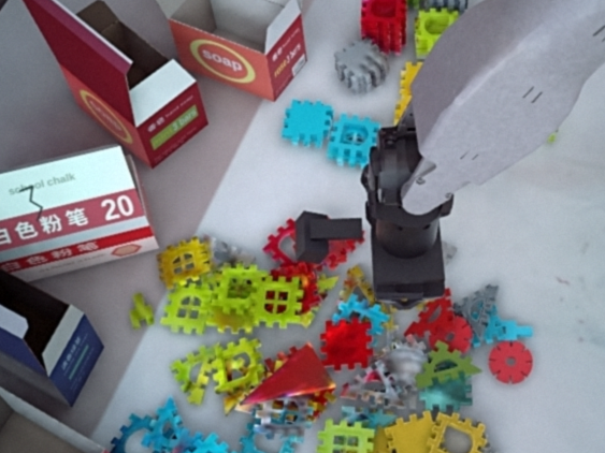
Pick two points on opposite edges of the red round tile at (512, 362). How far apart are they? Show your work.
Real span ≈ 4.3 cm
Opposite edges: (489, 362), (531, 362)
Span in the image = 531 - 489 = 42 px
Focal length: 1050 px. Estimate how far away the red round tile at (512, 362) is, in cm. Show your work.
Distance = focal length · real span / span in the image = 1050 · 4.3 / 42 = 107.5 cm
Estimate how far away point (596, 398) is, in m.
1.032
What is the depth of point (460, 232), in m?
1.122
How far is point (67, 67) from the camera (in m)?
1.105
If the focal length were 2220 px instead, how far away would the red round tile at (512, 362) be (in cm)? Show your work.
Distance = focal length · real span / span in the image = 2220 · 4.3 / 42 = 227.3 cm
